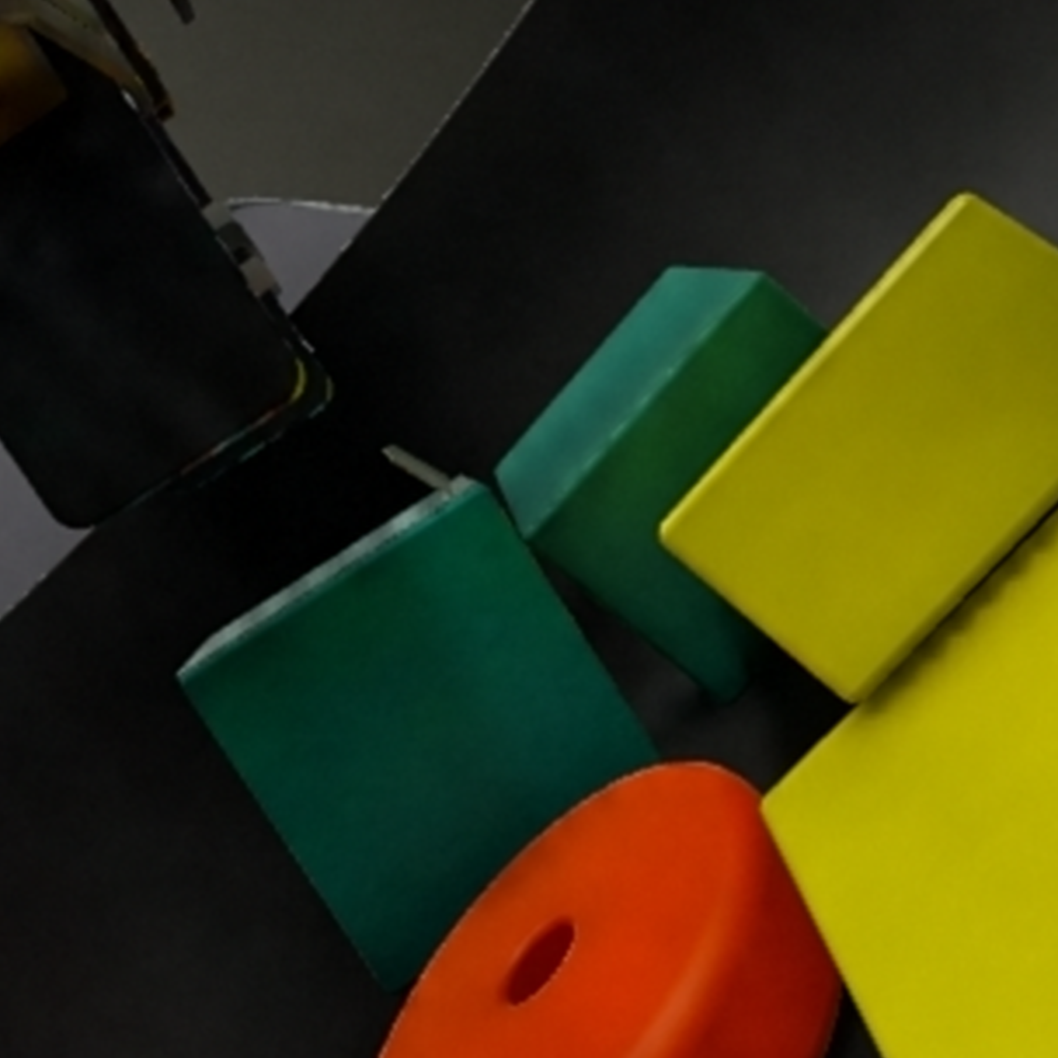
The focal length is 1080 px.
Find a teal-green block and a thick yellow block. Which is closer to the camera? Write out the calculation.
Teal-green block: at (377, 683), depth ≈ 9.1 cm
Thick yellow block: at (913, 492), depth ≈ 6.1 cm
Depths: 6.1 < 9.1
Closer: thick yellow block
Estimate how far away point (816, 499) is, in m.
0.062
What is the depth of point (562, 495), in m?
0.096
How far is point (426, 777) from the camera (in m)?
0.092
